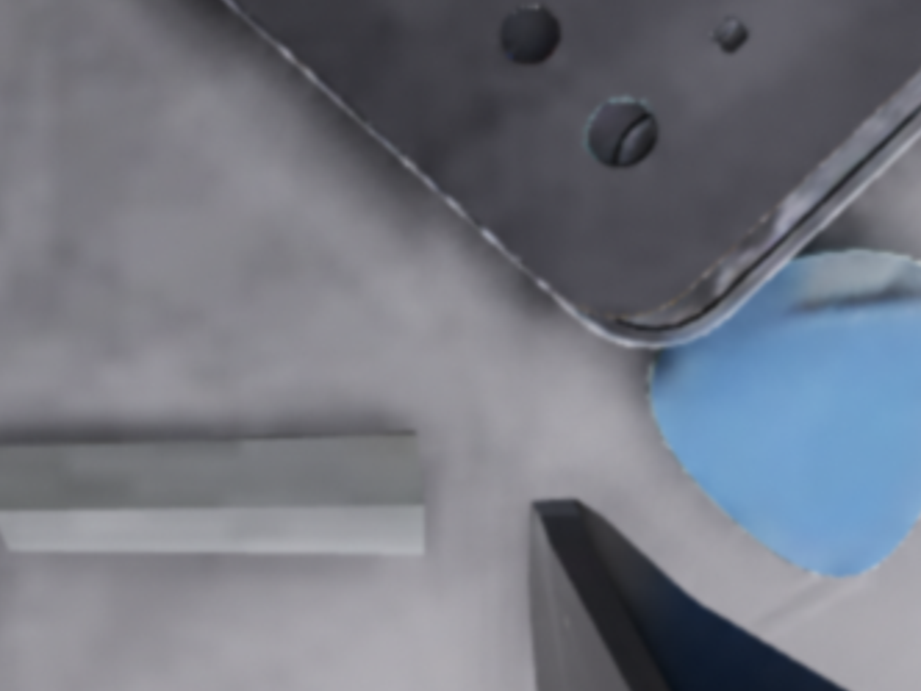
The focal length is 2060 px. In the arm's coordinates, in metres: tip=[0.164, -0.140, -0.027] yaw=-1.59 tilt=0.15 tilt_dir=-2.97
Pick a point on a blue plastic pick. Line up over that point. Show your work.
Blue plastic pick: pixel (833, 445)
Going straight down, the gripper lands at: (233, 578)
Gap right in the picture ≈ 0.059 m
Gap up in the picture ≈ 0.015 m
Picture right, in the arm's axes = (cos(yaw), sin(yaw)) = (cos(-1.59), sin(-1.59)) = (-0.019, -1.000)
Picture up, in the arm's axes = (-sin(yaw), cos(yaw)) = (1.000, -0.019)
Move = gap right · picture right + gap up · picture up = 0.059 · (-0.019, -1.000) + 0.015 · (1.000, -0.019) = (0.014, -0.059) m
Goal = tip + move = (0.164, -0.140) + (0.014, -0.059) = (0.178, -0.199) m
Length of the move = √(0.014² + (-0.059)²) = 0.061 m
Lined up to begin with (within 0.02 m)? 0.061 ≥ 0.02, so no
